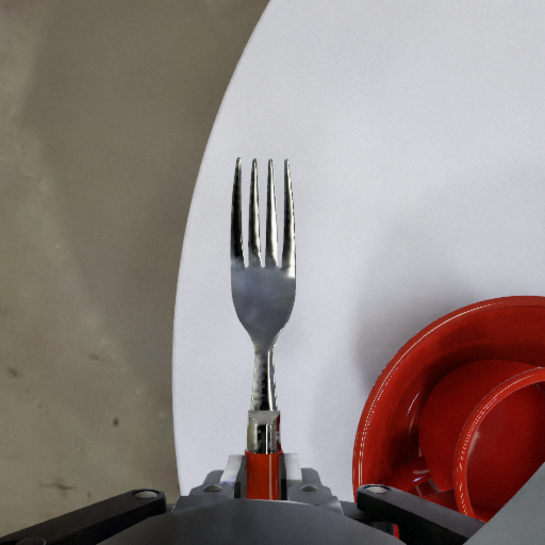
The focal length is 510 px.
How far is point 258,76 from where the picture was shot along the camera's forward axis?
1.019 feet

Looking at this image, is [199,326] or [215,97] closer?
[199,326]

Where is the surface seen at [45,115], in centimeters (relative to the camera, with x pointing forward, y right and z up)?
(108.4, -48.1, 33.2)

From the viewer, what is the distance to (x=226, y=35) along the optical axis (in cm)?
108.7

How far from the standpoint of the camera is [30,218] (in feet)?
3.49

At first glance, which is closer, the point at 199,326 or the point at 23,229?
the point at 199,326

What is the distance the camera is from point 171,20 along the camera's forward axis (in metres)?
1.09

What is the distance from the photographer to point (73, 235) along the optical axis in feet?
3.47

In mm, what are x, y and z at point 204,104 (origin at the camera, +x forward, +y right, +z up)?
(1075, -142, 352)

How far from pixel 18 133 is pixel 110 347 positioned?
0.49m

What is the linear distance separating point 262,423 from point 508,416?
0.547ft

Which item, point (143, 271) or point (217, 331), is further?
point (143, 271)

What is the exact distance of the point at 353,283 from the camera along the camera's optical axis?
0.977 ft

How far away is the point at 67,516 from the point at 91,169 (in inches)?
40.88

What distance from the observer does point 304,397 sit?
0.960ft

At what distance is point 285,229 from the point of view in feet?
0.65

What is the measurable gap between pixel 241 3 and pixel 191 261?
972mm
